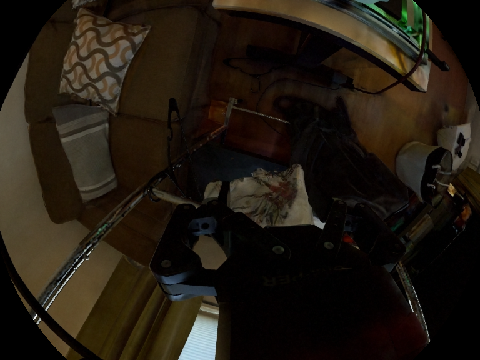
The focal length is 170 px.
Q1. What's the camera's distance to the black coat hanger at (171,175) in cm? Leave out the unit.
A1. 42.7

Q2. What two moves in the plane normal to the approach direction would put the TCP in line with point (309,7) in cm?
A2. right 12.5 / up 34.0

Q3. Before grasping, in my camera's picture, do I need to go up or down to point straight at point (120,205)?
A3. down

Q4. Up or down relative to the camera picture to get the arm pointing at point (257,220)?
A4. down

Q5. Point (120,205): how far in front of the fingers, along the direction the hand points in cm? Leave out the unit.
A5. 7.5

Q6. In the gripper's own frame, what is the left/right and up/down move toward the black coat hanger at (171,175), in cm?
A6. left 21.0 / down 8.5

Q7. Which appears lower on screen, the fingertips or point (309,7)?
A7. the fingertips

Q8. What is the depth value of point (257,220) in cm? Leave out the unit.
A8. 33.2

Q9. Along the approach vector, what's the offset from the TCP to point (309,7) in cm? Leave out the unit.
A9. 20.9

